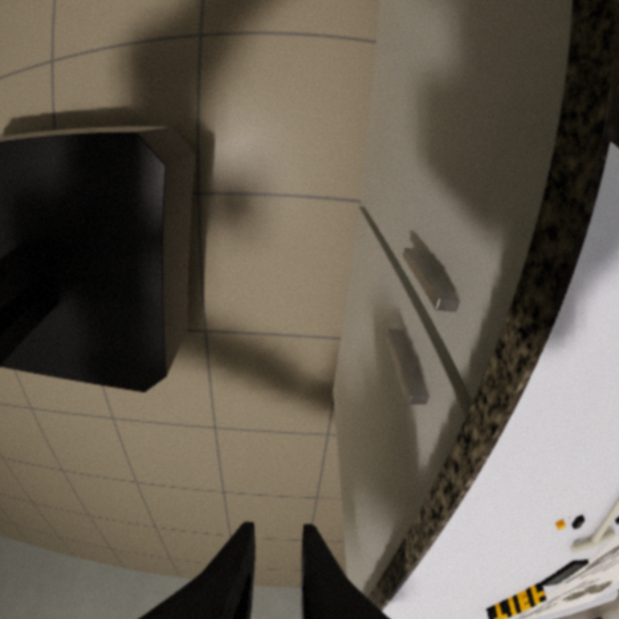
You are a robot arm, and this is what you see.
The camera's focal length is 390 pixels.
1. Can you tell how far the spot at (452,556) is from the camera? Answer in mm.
Close to 236 millimetres.
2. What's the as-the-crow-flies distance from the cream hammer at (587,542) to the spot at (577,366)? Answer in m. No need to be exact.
Somewhere around 0.23 metres.
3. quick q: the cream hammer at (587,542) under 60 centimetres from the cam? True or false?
true
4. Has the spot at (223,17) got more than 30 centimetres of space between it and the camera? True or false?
true
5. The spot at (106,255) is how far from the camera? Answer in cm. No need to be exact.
About 71 centimetres.
